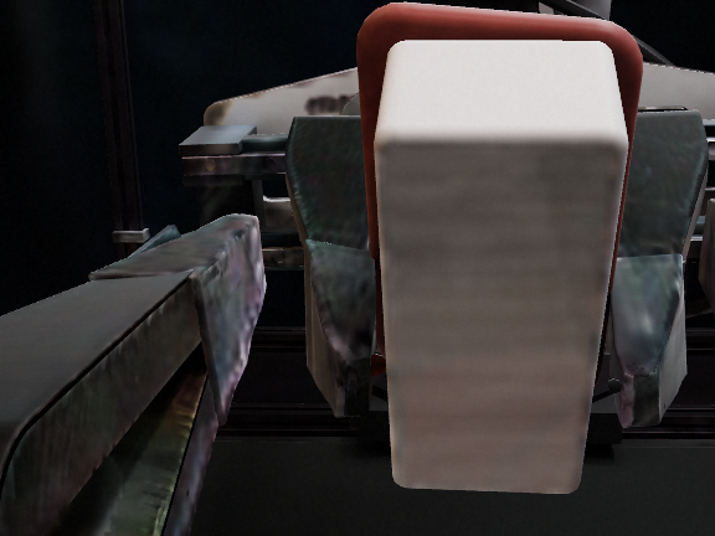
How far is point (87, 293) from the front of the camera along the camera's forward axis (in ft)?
0.364

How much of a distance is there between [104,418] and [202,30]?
0.811m

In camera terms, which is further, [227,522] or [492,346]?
[227,522]

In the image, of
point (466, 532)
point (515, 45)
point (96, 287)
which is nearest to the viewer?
point (96, 287)

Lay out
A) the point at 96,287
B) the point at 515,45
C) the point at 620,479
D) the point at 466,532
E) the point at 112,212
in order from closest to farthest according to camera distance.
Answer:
the point at 96,287
the point at 515,45
the point at 466,532
the point at 620,479
the point at 112,212

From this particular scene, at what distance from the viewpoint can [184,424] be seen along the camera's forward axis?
12.1 centimetres

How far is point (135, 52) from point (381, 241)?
2.607 ft

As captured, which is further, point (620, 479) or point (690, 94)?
point (620, 479)

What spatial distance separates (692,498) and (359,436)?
8.92 inches

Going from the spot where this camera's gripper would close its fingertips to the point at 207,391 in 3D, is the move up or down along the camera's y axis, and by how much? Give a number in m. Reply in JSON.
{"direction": "down", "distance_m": 0.022}

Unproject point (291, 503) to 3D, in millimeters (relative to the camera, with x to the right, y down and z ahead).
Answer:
(-43, 154, 660)

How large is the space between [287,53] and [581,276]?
0.766 meters

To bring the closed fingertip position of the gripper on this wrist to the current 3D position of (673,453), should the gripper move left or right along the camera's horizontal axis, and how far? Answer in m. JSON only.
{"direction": "right", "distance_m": 0.206}

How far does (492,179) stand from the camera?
126 millimetres

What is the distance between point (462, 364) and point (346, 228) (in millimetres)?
47

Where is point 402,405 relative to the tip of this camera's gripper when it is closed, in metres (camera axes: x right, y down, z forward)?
(-0.010, 0.028, 0.011)

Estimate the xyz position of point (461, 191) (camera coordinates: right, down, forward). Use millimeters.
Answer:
(13, -10, 128)

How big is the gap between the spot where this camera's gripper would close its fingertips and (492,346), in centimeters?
1.8

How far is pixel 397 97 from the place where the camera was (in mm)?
129

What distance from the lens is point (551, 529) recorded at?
0.617 metres

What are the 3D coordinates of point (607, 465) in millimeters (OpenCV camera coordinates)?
(173, 137, 691)

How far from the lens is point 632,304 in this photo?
16.6 centimetres

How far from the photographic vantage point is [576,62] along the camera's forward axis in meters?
0.133

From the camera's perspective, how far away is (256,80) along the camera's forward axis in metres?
0.876

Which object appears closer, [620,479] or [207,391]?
[207,391]

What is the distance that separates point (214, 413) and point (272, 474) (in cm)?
58.3

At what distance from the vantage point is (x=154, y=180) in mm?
916
